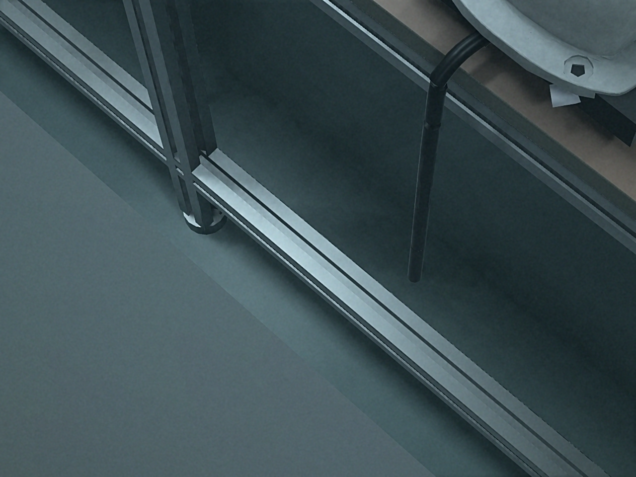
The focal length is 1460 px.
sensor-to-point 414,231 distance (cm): 104
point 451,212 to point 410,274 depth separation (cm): 54
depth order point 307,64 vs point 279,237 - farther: point 307,64
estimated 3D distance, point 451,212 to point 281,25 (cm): 32
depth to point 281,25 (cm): 175
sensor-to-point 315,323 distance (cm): 161
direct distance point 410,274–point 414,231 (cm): 8
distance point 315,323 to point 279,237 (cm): 18
